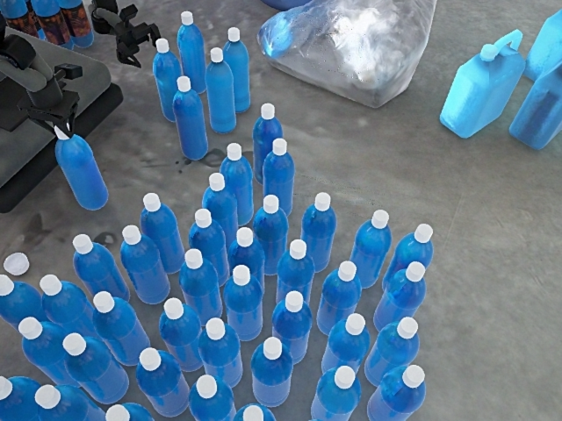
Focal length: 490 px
Looking at this photo, what's the depth of point 326,357? [millimetres]
Answer: 963
What's the straight distance from point 364,29 over to the unlabelled blue bottle seen at 409,295? [millimetres]
Answer: 912
does the camera sit more than 700 mm from the unlabelled blue bottle seen at 409,295
Write 1 for yes and 0 for no.
Answer: 1
Find the real distance, not the image one, between point 212,276 and point 326,357. [millimetres]
Answer: 274
How far away does point 43,153 sit from the point where this was shot? [millimetres]
Answer: 1251
How long would a straight line from point 242,338 to point 369,101 be? [millimetres]
Answer: 858
